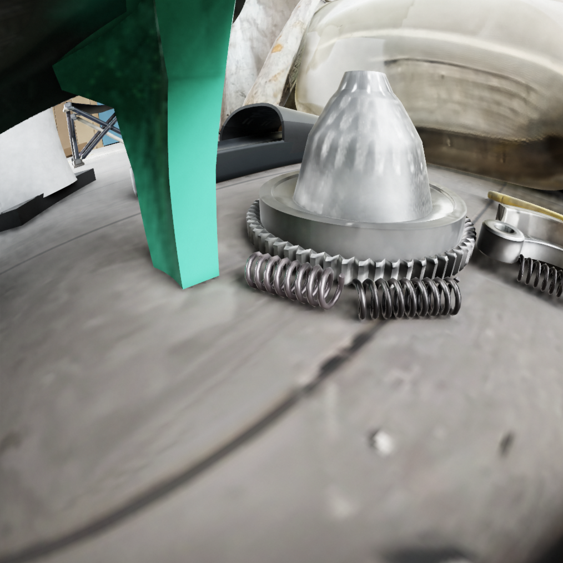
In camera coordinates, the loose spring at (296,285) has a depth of 8.4 centimeters.
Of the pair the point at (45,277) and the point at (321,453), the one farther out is the point at (45,277).
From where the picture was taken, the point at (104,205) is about 21.6 centimeters away.
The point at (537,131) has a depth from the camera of 18.8 centimeters.
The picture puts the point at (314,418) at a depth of 5.7 centimeters.
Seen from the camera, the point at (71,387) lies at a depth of 6.1 centimeters.
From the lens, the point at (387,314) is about 7.7 centimeters away.
